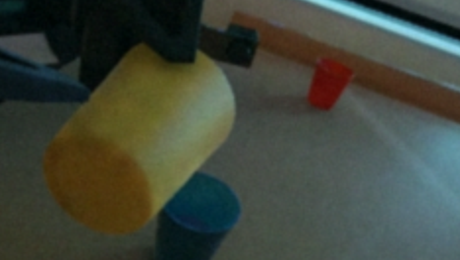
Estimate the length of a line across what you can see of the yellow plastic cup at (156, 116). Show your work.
Physical size ≈ 10.2 cm
Opposite edges: (67, 214), (210, 58)
Size in pixels = √((210 − 67)² + (214 − 58)²) = 212 px
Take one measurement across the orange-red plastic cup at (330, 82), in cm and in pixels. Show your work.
Physical size ≈ 10.6 cm
Opposite edges: (323, 110), (337, 61)
Size in pixels = √((337 − 323)² + (110 − 61)²) = 51 px
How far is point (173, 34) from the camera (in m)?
0.31
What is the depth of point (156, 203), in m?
0.17
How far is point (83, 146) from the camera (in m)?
0.17
